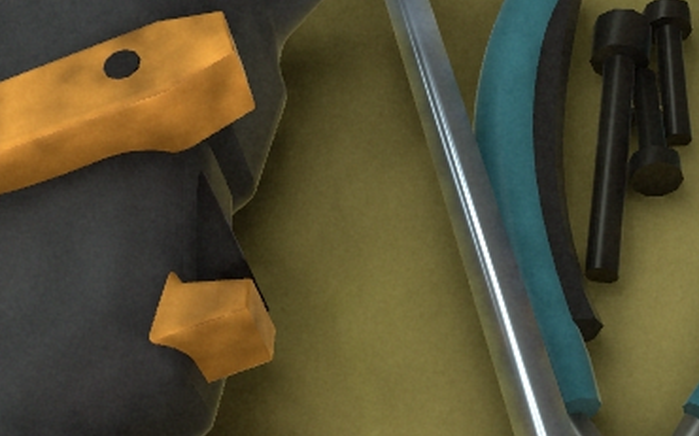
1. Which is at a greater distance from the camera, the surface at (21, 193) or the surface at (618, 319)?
It's the surface at (618, 319).
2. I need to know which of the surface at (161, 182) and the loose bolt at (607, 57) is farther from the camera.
My answer is the loose bolt at (607, 57).
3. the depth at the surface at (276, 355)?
Close to 188 millimetres.
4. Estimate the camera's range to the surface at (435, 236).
About 196 millimetres.
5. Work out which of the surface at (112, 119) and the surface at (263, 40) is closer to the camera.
The surface at (112, 119), I think.
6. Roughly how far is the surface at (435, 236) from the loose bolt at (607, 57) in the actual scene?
Around 49 millimetres, point to point.
